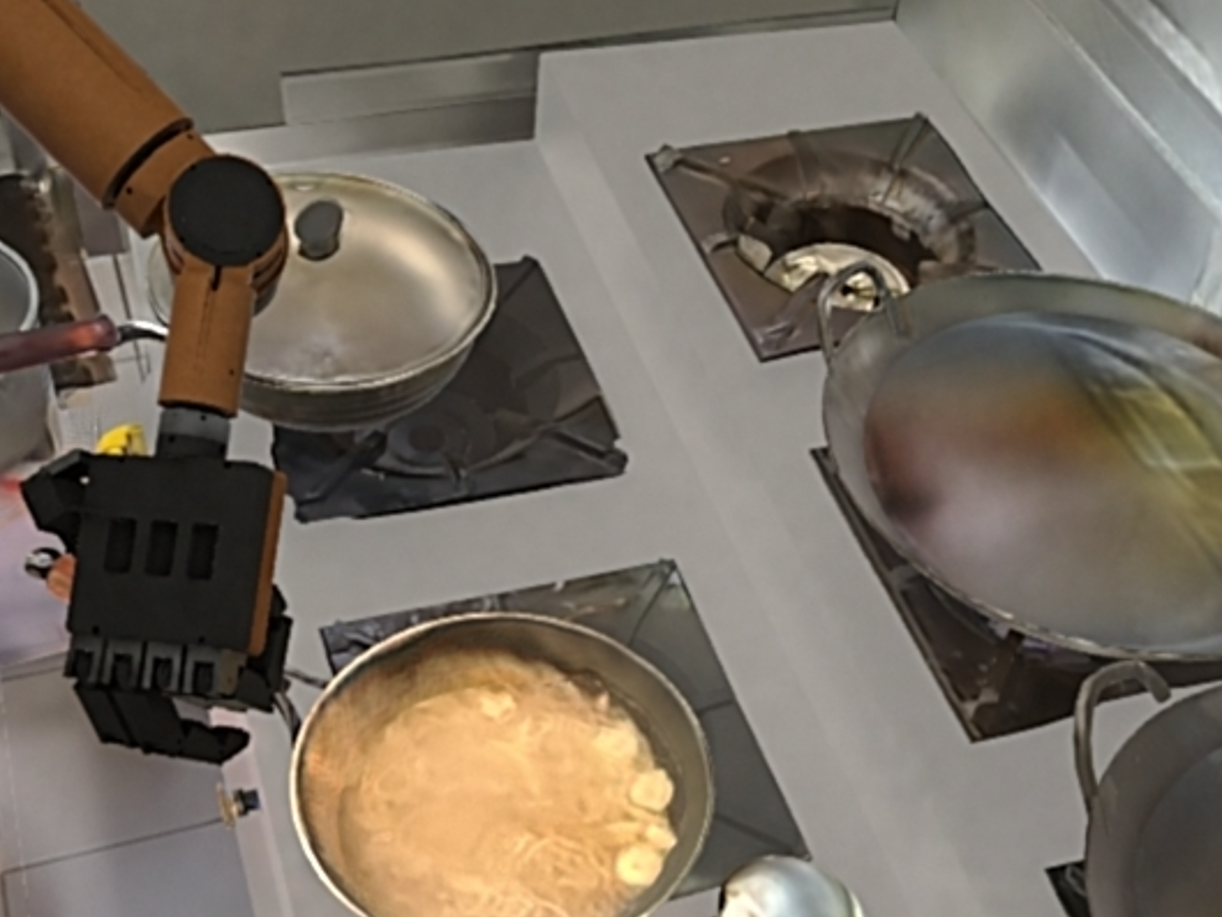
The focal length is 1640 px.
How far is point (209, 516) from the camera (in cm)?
102.0
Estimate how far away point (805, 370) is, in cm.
140.3
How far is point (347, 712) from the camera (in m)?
1.16
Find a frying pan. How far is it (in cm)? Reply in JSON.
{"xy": [507, 770], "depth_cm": 116.9}
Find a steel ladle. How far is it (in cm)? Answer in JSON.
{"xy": [791, 897], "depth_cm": 113.3}
